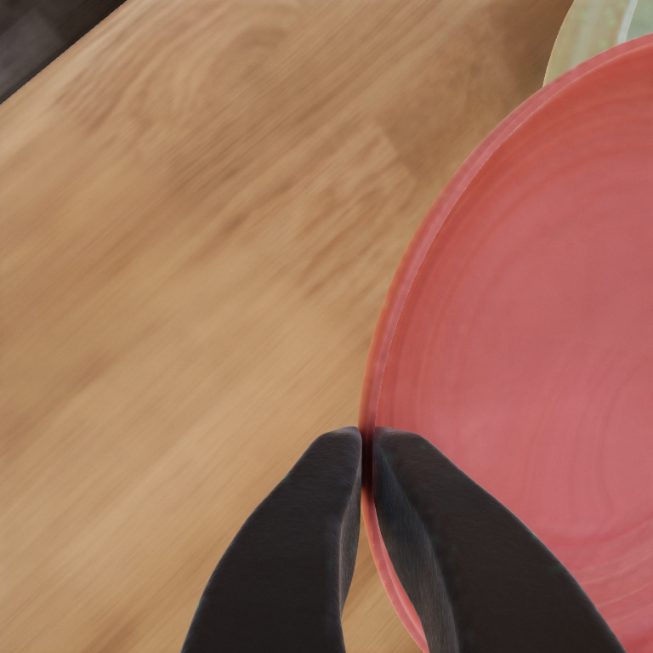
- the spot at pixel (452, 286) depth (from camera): 17.3 cm
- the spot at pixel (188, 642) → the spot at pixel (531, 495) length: 14.8 cm
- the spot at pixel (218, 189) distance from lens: 28.4 cm
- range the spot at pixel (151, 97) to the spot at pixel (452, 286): 16.1 cm
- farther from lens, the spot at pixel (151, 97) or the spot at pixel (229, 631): the spot at pixel (151, 97)
